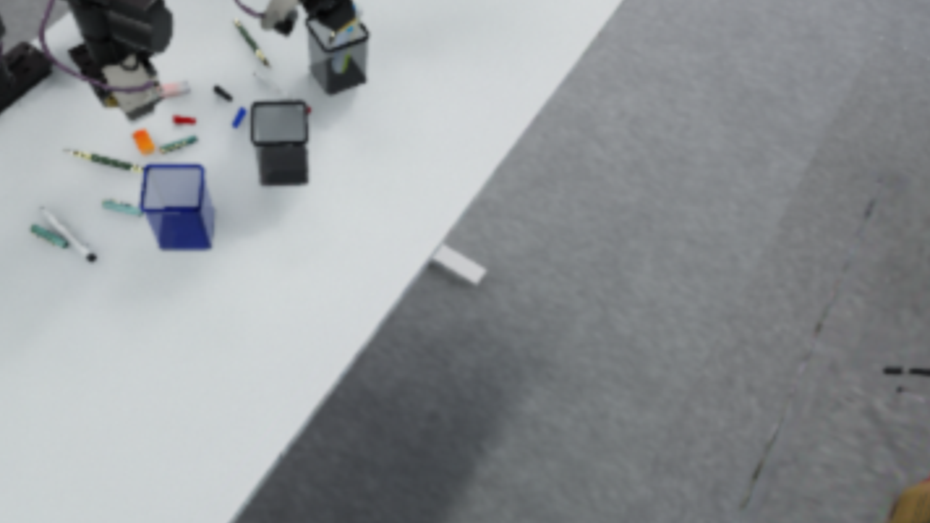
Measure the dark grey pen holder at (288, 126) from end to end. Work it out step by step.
Real size ≈ 12.5 cm
Opposite edges: (279, 100), (279, 185)
Size in the image = 185 - 100 = 85 px
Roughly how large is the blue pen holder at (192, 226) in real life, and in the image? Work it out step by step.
Real size ≈ 12.4 cm
Opposite edges: (176, 164), (176, 251)
Size in the image = 251 - 164 = 87 px
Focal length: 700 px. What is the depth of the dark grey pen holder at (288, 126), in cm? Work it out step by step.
Depth = focal length × real size / size in the image = 700 × 12.5 / 85 = 102.9 cm
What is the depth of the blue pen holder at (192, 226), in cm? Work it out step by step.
Depth = focal length × real size / size in the image = 700 × 12.4 / 87 = 99.8 cm
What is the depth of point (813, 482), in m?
1.986
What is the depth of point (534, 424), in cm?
202.4
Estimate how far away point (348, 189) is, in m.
1.114
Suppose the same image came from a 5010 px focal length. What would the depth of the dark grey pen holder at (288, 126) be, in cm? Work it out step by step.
Depth = focal length × real size / size in the image = 5010 × 12.5 / 85 = 736.8 cm
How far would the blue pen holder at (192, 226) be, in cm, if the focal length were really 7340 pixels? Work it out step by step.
Depth = focal length × real size / size in the image = 7340 × 12.4 / 87 = 1046.2 cm
